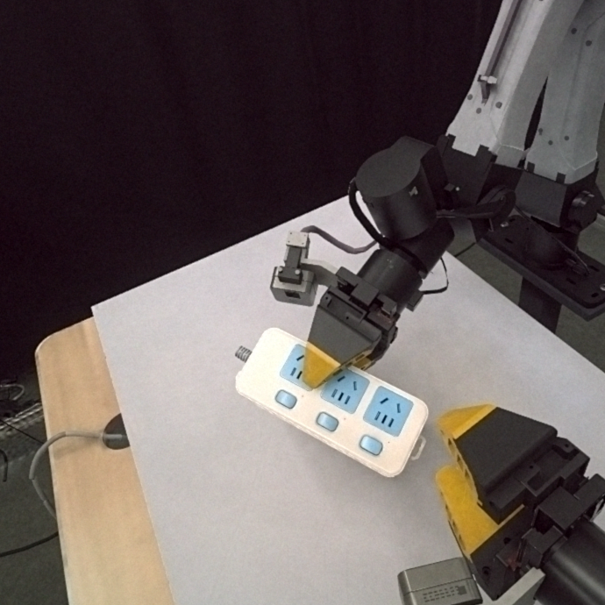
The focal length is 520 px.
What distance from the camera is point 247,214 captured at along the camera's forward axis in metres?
1.76

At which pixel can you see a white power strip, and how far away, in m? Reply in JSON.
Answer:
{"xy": [346, 416], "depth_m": 0.447}

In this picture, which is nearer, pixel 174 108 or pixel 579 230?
pixel 579 230

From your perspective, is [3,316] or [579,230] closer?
[579,230]

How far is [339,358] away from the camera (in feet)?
1.44

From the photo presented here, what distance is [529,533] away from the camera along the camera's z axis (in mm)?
277

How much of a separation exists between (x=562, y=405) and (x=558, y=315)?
262 mm

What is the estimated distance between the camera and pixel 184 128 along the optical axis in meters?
1.49

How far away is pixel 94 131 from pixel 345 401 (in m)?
1.23

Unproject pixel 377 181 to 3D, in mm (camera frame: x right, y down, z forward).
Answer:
(63, -102, 436)

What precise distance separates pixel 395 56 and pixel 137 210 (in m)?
0.97

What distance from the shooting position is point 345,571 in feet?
1.53

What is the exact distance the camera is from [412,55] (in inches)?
67.46

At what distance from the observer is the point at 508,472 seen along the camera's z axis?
28.8cm

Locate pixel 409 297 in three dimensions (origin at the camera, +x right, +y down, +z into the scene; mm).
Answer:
(101, -5, 484)

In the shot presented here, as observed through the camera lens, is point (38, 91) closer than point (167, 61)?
Yes

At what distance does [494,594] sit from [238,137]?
4.789ft

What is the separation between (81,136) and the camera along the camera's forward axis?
1.37 metres
